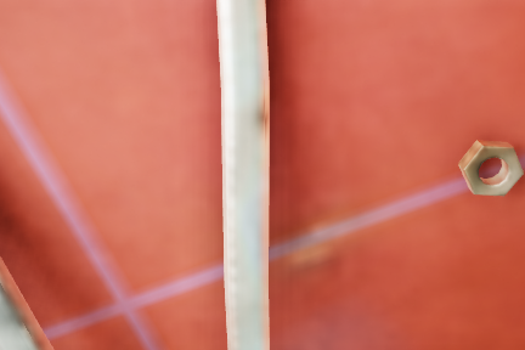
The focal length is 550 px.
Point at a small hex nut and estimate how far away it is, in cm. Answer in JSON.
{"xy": [496, 147], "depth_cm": 10.7}
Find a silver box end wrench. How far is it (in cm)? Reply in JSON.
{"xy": [241, 184], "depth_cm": 10.3}
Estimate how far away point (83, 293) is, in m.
0.127
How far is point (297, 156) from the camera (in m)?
0.113
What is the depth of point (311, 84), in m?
0.107
